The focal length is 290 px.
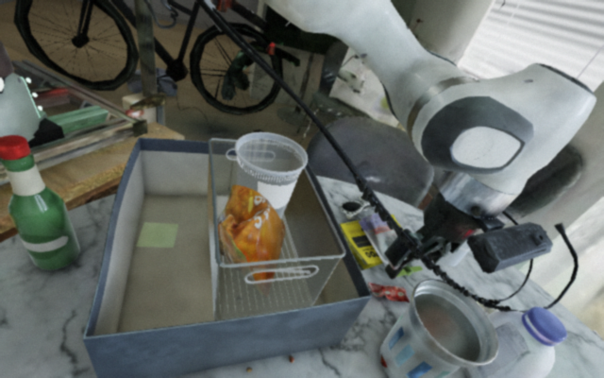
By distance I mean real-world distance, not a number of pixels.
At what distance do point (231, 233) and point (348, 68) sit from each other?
64.98 inches

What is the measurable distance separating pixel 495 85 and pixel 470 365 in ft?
0.927

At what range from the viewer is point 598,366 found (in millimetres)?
467

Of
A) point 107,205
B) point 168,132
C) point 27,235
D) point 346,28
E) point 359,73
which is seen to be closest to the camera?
point 346,28

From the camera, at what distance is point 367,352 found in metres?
0.389

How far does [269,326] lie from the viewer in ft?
0.954

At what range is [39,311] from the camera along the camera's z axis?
1.086 feet

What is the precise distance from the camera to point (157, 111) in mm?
743

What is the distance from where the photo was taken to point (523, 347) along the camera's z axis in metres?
0.331

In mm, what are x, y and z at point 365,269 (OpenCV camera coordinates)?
(112, 141, 503)

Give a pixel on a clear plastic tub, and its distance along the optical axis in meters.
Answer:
(266,151), 0.510 meters

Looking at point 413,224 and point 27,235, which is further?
point 413,224

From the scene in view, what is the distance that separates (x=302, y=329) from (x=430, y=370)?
0.489 feet

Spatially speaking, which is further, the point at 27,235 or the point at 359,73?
the point at 359,73

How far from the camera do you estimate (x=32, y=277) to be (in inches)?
14.08

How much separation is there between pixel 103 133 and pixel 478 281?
2.671 ft

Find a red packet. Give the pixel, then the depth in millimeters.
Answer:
(401, 294), 466 millimeters

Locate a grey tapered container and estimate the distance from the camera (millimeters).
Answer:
(430, 328), 386 millimeters

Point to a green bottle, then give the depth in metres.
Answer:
(32, 206), 0.313 metres

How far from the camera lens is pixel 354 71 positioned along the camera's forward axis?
174.9cm

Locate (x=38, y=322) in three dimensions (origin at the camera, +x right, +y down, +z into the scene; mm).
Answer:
(-296, 150, 322)
